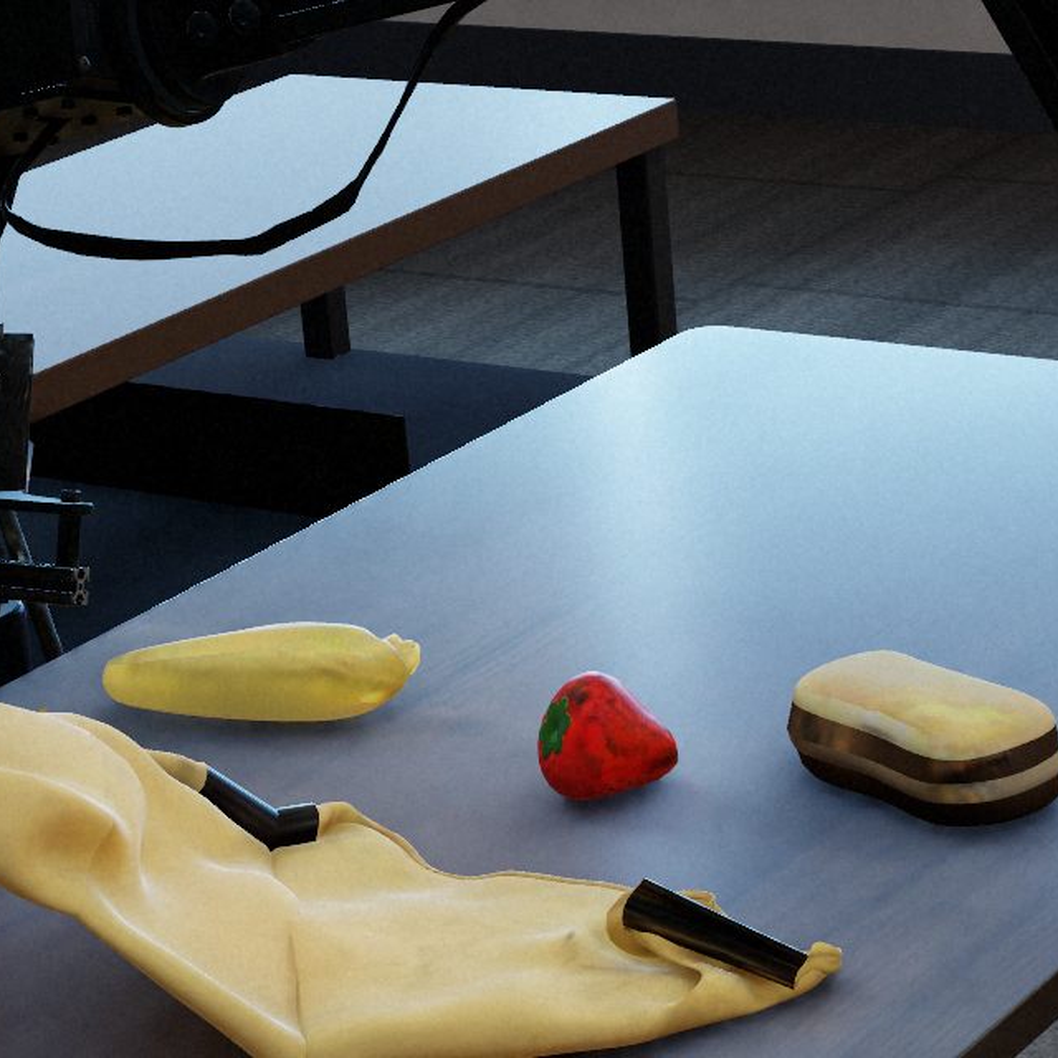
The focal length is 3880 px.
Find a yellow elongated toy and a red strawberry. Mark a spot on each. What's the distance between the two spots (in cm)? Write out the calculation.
Yellow elongated toy: pixel (341, 681), depth ~ 127.0 cm
Red strawberry: pixel (624, 741), depth ~ 118.6 cm
Difference in the image plane ~ 9.0 cm
Depth difference = 127.0 - 118.6 = 8.4 cm
Distance = sqrt(difference in the image plane**2 + depth difference**2) = sqrt(9.0**2 + 8.4**2) = 12.3 cm
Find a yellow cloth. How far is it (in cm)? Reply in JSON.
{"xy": [252, 951], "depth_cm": 107.0}
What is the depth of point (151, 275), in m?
1.462
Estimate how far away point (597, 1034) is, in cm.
102.8
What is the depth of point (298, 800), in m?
1.226
